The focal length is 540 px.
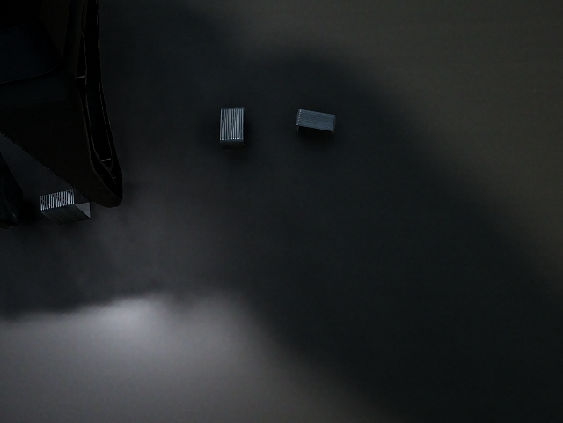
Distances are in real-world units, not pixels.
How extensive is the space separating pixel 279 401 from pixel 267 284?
0.109 feet

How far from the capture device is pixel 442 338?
0.15 meters

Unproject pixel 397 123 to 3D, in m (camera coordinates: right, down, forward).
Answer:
(0.037, -0.028, 0.174)

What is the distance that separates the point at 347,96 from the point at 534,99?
5.9 cm

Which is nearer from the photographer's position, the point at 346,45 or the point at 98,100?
the point at 98,100

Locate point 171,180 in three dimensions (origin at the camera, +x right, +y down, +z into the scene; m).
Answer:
(-0.035, -0.010, 0.174)

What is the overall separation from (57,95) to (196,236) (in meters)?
0.08

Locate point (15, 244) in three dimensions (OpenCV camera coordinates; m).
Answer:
(-0.084, 0.010, 0.172)

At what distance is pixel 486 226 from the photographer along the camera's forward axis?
16.1 cm

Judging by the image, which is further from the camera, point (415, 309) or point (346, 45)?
point (346, 45)

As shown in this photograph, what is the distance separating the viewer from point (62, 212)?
6.45 inches

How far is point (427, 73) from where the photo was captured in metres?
0.18

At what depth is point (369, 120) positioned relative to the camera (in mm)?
175

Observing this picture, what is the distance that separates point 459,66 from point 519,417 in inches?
4.26

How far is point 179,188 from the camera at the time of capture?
17.3 cm

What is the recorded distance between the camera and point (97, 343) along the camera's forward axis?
16.0cm

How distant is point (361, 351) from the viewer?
153 mm

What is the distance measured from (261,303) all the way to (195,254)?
26 millimetres

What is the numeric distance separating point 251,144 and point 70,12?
79 millimetres

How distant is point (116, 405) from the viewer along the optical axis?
0.15 metres
